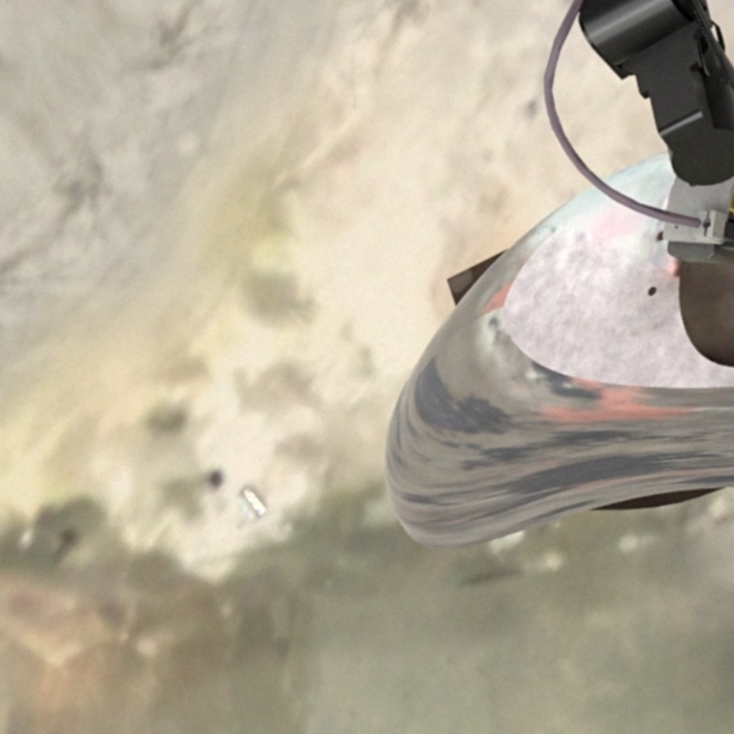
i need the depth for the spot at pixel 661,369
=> 3.55 m
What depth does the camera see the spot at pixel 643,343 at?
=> 3.57 m
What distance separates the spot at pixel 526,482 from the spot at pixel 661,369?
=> 0.24 m
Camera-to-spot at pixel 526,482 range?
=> 3.74 m
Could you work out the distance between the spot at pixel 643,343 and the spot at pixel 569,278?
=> 0.11 m
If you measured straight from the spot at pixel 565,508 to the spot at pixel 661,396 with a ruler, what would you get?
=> 0.26 m
